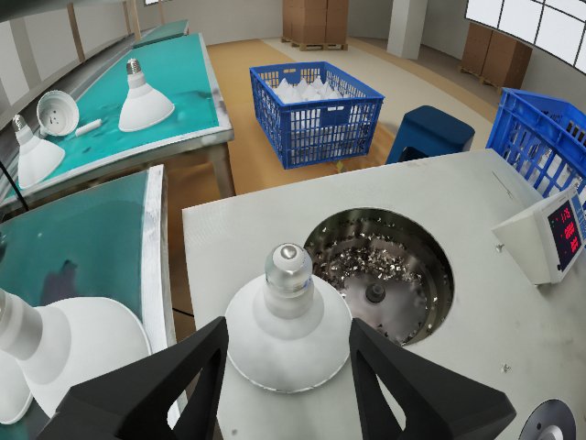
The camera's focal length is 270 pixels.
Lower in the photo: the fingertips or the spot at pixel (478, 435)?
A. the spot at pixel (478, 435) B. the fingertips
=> A. the spot at pixel (478, 435)
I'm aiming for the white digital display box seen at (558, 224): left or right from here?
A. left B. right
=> B. right
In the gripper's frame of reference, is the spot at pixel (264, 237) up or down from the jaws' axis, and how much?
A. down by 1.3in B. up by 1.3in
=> A. down by 1.3in
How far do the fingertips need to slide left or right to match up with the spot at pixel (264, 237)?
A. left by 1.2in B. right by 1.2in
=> A. left by 1.2in
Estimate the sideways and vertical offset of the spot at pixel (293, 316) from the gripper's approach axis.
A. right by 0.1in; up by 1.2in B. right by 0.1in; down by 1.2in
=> B. right by 0.1in; down by 1.2in
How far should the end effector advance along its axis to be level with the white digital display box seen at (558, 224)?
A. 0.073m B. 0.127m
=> B. 0.127m
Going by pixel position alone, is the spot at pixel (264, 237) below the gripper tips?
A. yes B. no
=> B. no
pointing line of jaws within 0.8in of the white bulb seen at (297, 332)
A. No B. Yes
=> A. No
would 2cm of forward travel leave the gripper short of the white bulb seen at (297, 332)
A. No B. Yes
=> B. Yes
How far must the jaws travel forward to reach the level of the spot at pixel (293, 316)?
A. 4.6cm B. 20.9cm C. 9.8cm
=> A. 4.6cm
